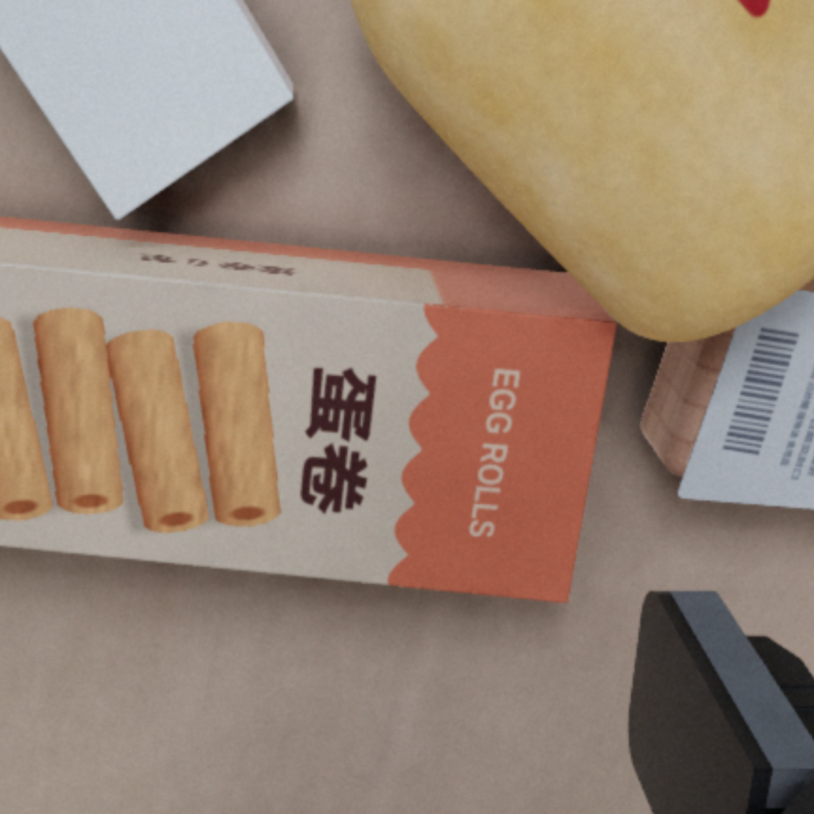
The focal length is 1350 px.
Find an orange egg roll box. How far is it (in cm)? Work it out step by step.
Pixel: (95, 446)
Endpoints: (178, 564), (211, 238)
Apparent size = √((211 − 178)² + (564 − 238)²) = 328 px
Real size ≈ 9.6 cm
Distance from the camera = focal length × real size ÷ apparent size = 1350 × 9.6 ÷ 328 = 39.5 cm
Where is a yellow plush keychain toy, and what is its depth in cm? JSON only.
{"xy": [758, 89], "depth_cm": 30.2}
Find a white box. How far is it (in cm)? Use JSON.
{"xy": [174, 70], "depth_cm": 35.8}
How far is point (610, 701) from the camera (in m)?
0.478
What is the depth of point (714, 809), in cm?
12.4
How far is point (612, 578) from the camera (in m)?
0.458
